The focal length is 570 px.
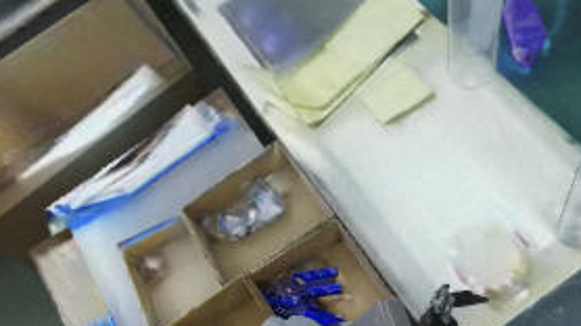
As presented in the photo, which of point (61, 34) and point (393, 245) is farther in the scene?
point (61, 34)

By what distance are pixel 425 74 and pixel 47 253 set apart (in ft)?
2.452

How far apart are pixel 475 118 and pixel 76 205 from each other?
0.743 meters

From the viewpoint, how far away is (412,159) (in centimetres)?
95.9

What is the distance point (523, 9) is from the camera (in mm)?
1069

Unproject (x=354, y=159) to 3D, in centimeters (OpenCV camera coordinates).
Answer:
(11.3, -0.3, 98.8)

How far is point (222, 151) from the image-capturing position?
112.4cm

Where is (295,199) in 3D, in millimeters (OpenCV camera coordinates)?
(13, 67, 1018)

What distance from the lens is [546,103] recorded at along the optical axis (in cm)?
96.1

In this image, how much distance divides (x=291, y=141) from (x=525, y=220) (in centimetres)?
42.7

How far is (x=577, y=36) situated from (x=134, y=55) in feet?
3.239

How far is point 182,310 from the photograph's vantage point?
3.129ft

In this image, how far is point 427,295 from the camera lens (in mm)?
822

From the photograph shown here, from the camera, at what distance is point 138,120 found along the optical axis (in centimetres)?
137.6

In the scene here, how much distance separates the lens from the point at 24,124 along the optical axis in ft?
4.646

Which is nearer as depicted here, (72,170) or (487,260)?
(487,260)

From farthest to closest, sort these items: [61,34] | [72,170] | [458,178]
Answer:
[61,34] → [72,170] → [458,178]
